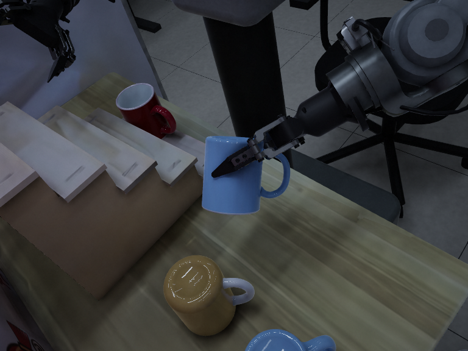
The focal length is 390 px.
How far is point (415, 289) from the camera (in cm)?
56.0
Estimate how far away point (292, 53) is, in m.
2.28
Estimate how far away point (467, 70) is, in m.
0.41
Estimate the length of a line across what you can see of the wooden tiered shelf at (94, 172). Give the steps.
True size ~ 32.4 cm
Opposite edges: (17, 107), (164, 232)
Size in the image = sqrt((164 - 17)**2 + (232 - 107)**2) = 193 px
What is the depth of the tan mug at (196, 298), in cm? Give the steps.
True size ~ 8.6 cm
Opposite edges: (179, 318), (221, 271)
Size in the image = sqrt((221 - 179)**2 + (318 - 271)**2) = 63 px
Depth = focal length * true size / size in the image = 390 * 8.6 / 63 = 53.2 cm
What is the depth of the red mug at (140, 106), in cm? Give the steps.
True size ~ 12.2 cm
Opposite edges: (127, 87), (162, 137)
Size in the image = sqrt((162 - 127)**2 + (137 - 87)**2) = 61 px
Depth = focal length * true size / size in the image = 390 * 12.2 / 61 = 78.0 cm
